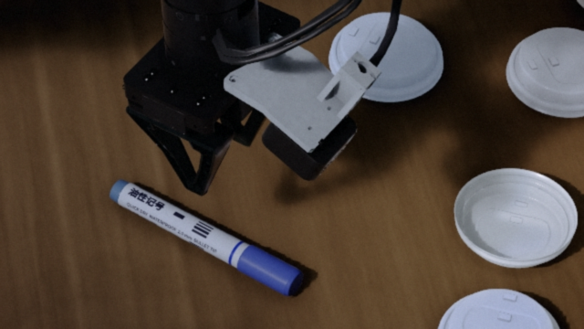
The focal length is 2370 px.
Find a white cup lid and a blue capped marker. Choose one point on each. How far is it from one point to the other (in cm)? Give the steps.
White cup lid: at (537, 217), depth ≈ 159.0 cm
Blue capped marker: at (145, 202), depth ≈ 156.7 cm
Gap across the image ≈ 26.2 cm
Depth gap = 159.0 - 156.7 = 2.3 cm
Straight-line distance = √(gap across the image² + depth gap²) = √(26.2² + 2.3²) = 26.3 cm
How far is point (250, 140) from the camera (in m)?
1.51
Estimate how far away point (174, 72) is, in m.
1.42
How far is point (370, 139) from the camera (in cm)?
163.6
